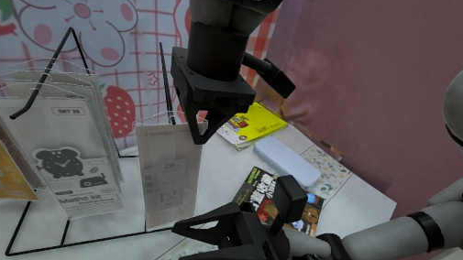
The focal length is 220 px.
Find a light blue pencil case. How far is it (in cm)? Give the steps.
Location: (275, 147)
Endpoints: (257, 141), (314, 183)
Apparent span = √((314 − 257)² + (183 − 141)²) = 71 px
True span ≈ 20.4 cm
Distance from the camera = focal length × true span ÷ apparent span = 220 × 20.4 ÷ 71 = 63.2 cm
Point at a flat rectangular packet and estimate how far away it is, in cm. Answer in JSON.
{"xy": [161, 173], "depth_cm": 30.5}
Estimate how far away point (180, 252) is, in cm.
40.8
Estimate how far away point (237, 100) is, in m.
0.236
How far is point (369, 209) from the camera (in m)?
0.612
